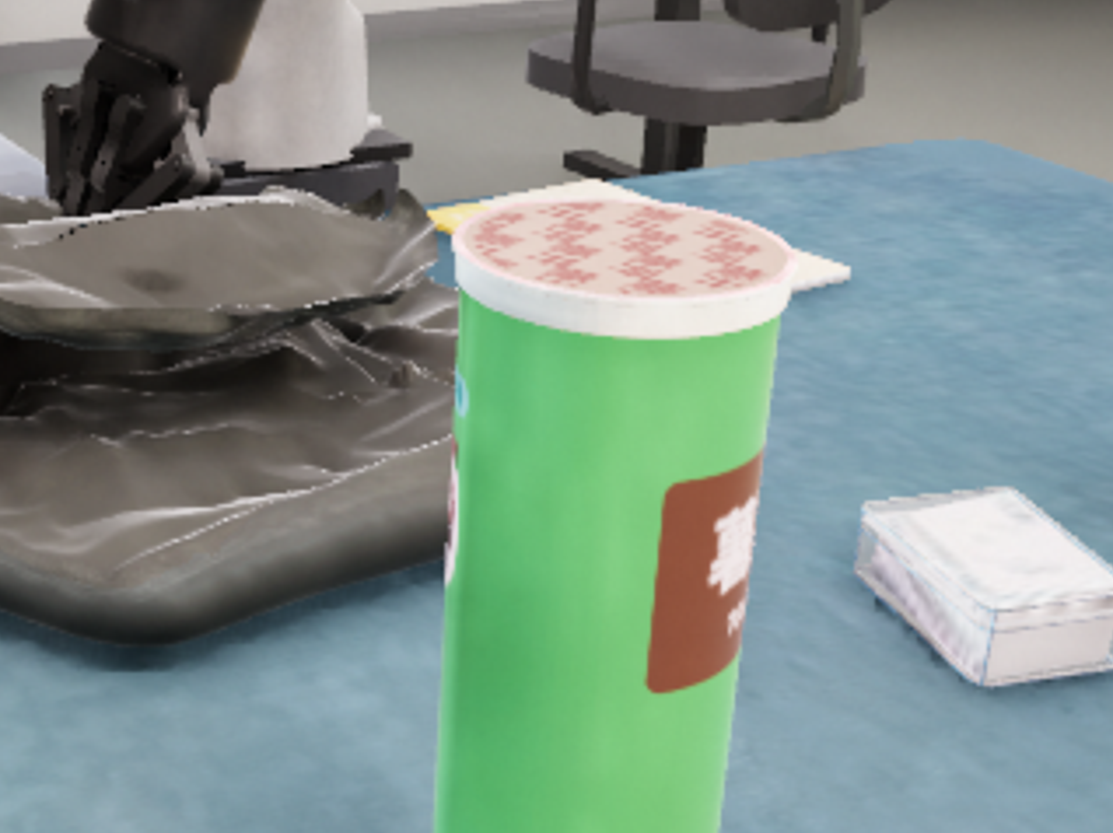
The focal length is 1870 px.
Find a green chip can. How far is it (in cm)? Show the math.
Pixel: (617, 813)
Endpoints: (441, 681), (734, 704)
Span in the image = √((734 − 441)² + (704 − 681)²) = 294 px
Physical span ≈ 6.4 cm
Depth = focal length × physical span ÷ span in the image = 1870 × 6.4 ÷ 294 = 40.7 cm
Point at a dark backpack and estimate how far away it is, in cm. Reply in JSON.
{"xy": [201, 498], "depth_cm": 68.2}
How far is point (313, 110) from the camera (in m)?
1.20
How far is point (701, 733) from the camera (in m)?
0.40
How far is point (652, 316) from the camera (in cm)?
35.5
